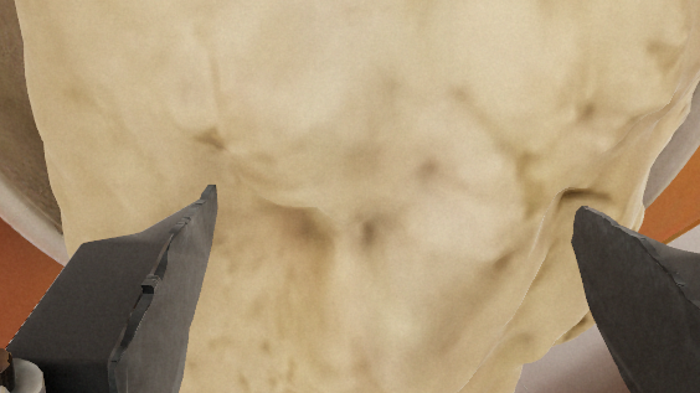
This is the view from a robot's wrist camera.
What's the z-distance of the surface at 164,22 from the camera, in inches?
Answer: The camera is 4.9in from the surface at 164,22.
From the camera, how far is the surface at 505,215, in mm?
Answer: Looks like 133mm.
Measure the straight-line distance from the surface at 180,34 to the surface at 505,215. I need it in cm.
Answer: Approximately 6.8cm.
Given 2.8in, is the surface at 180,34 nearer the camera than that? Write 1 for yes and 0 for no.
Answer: 0
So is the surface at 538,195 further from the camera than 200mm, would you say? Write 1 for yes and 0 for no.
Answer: 0
